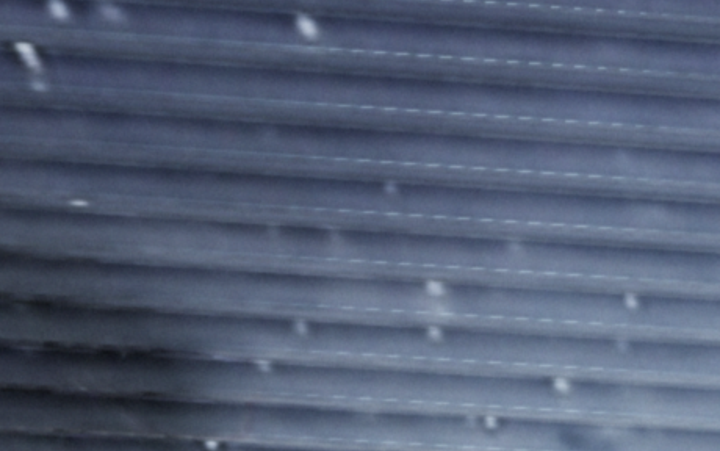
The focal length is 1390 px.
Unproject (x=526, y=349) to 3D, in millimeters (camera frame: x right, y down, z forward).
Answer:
(16, 12, 130)

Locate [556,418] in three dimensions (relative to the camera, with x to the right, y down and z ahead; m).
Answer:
(0.019, 0.019, 0.134)

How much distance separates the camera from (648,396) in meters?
0.133

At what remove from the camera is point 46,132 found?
120 millimetres

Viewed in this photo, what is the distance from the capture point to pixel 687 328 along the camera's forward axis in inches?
5.01

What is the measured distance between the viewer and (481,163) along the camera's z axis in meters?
0.120

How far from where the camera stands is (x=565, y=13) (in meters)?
0.113

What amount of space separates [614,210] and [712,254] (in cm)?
1.1

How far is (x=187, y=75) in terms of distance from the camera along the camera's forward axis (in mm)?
118

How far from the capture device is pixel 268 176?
123mm

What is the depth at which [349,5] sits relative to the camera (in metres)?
0.114

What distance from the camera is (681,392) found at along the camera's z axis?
133 millimetres

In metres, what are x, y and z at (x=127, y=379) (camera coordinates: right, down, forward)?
(-0.022, 0.015, 0.132)
